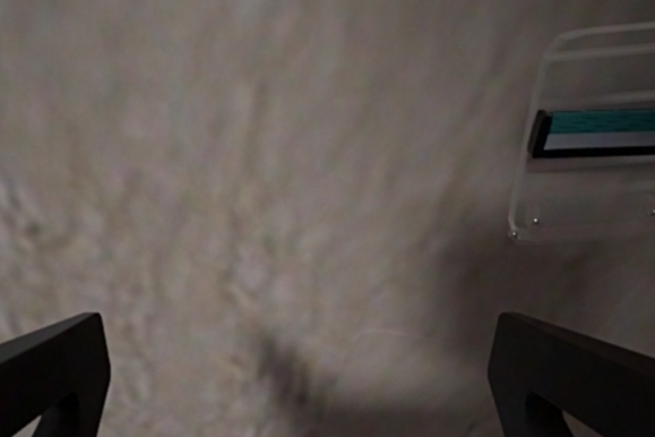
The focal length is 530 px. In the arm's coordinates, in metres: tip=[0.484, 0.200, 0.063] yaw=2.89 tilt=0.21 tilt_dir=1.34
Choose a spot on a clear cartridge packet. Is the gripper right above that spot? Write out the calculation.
Clear cartridge packet: at (645, 119)
Spot straight below the gripper: (294, 181)
Offset right in the image ≈ 0.080 m
Offset up in the image ≈ 0.022 m
Image right, in the arm's axes = (cos(yaw), sin(yaw)) = (cos(2.89), sin(2.89)) = (-0.969, 0.249)
Image up, in the arm's axes = (-sin(yaw), cos(yaw)) = (-0.249, -0.969)
Move = offset right × image right + offset up × image up = 0.080 × (-0.969, 0.249) + 0.022 × (-0.249, -0.969) = (-0.083, -0.001) m
New position = tip + move = (0.484, 0.200) + (-0.083, -0.001) = (0.401, 0.199) m
Distance to move = √((-0.083)² + (-0.001)²) = 0.083 m
Lined up (within 0.02 m)? 0.083 ≥ 0.02, so no
